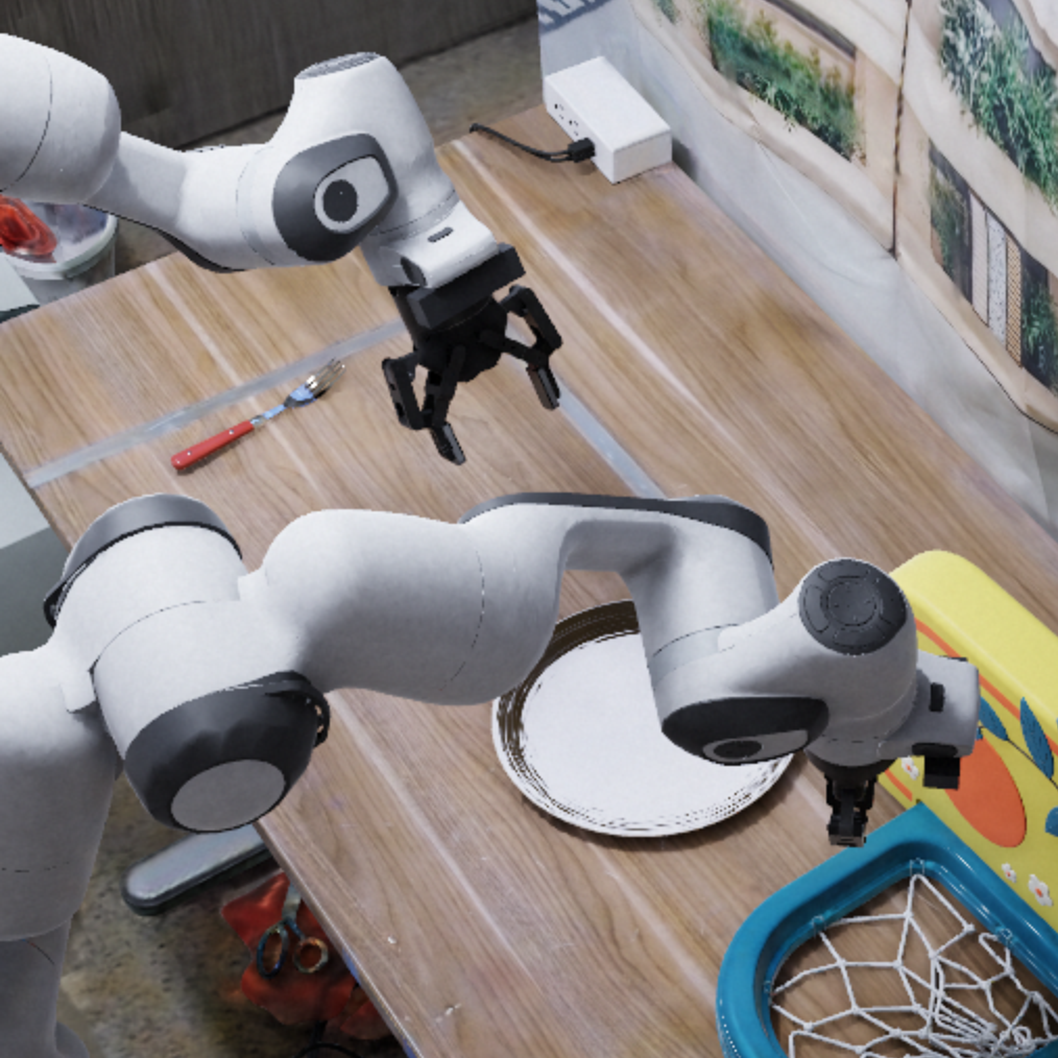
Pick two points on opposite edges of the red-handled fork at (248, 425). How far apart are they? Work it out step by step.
True size ≈ 18.9 cm
Endpoints: (176, 469), (342, 369)
Apparent size = √((342 − 176)² + (469 − 369)²) = 194 px
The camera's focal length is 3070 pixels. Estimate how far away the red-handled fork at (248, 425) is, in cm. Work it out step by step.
Distance = focal length × true size / apparent size = 3070 × 18.9 / 194 = 299.1 cm
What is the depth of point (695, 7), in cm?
291.6
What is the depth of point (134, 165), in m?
2.339
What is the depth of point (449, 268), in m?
2.366
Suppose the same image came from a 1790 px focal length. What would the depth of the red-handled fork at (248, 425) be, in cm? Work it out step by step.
Distance = focal length × true size / apparent size = 1790 × 18.9 / 194 = 174.4 cm
